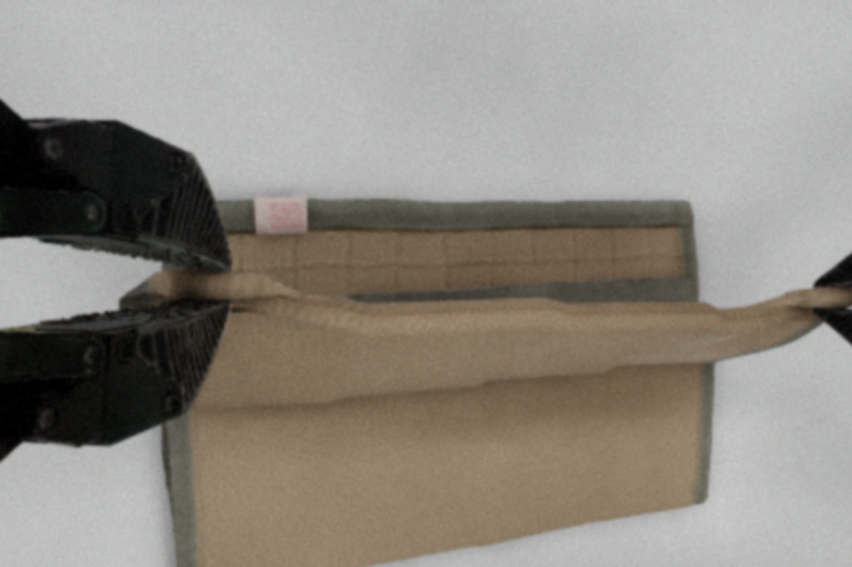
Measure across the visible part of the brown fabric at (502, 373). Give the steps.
True size ≈ 20.7 cm
Edges: (472, 202), (531, 535)
Apparent size = √((531 − 472)² + (535 − 202)²) = 338 px
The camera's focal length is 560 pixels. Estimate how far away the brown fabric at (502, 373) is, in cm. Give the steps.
Distance from the camera = focal length × true size ÷ apparent size = 560 × 20.7 ÷ 338 = 34.3 cm
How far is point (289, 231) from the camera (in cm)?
30.3
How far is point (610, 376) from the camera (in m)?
0.356
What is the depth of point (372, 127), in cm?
31.7
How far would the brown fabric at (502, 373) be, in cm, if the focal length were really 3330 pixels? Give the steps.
Distance from the camera = focal length × true size ÷ apparent size = 3330 × 20.7 ÷ 338 = 203.9 cm
